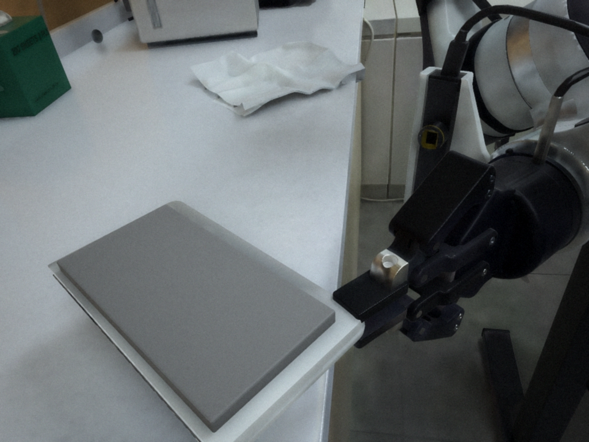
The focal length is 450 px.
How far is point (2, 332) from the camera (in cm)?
32.6
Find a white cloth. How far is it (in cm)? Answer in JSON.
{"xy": [319, 71], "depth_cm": 69.3}
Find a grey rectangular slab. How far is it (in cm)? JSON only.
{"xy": [229, 357], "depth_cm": 20.1}
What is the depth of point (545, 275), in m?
1.47
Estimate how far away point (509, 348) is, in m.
1.20
